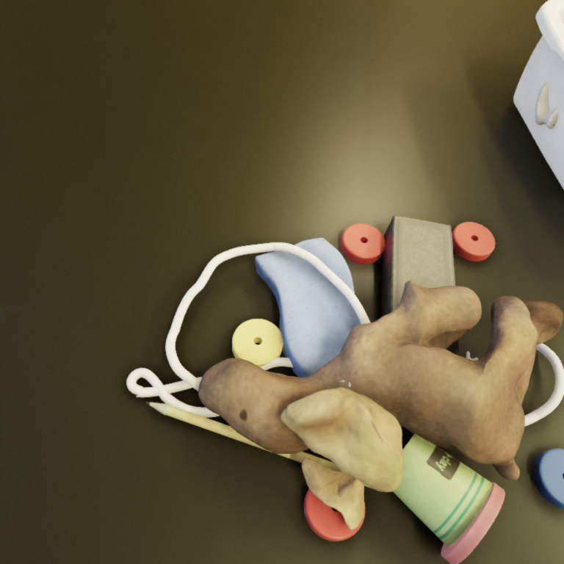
- What's the range from the camera to the brown plush toy at [418, 368]?
[A] 39.8 centimetres [B] 27.5 centimetres
- [B] 27.5 centimetres
- hey which is further back, the red disc at [358, 236] or the green tapered container at [458, 490]
[A] the green tapered container [B] the red disc
- [B] the red disc
- Need to know if the thin stick at [175, 413] is further from the camera than the white string at [276, 247].
[A] No [B] Yes
- [A] No
- Which one is farther, camera-wise: the surface at [411, 427] or the surface at [531, 239]?
[A] the surface at [531, 239] [B] the surface at [411, 427]
- [A] the surface at [531, 239]
- Given the surface at [497, 211] and the yellow disc at [259, 334], return the one farther from the camera.
[A] the surface at [497, 211] [B] the yellow disc at [259, 334]
- [A] the surface at [497, 211]
